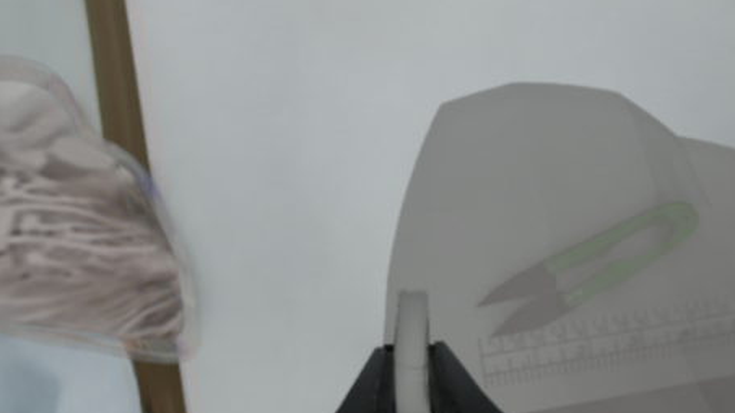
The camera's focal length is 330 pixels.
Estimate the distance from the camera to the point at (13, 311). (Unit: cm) 14.1
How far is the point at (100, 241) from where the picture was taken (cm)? 15.0
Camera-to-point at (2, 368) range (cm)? 15.2
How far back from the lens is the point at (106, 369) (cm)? 15.1
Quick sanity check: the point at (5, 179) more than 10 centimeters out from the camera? Yes.
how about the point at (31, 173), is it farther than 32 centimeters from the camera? No.
